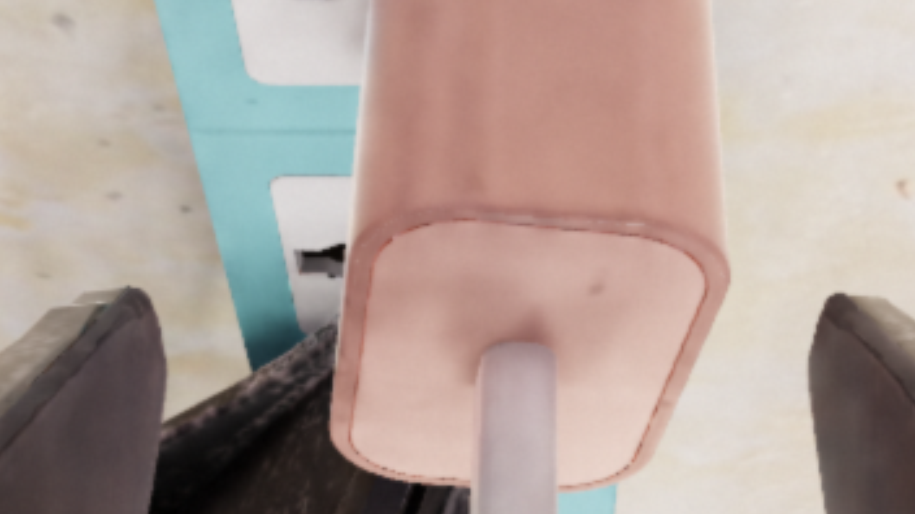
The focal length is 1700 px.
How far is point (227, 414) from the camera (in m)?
0.204
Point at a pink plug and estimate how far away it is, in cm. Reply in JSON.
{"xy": [482, 286], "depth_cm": 12.3}
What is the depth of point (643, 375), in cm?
13.3
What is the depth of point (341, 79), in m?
0.171
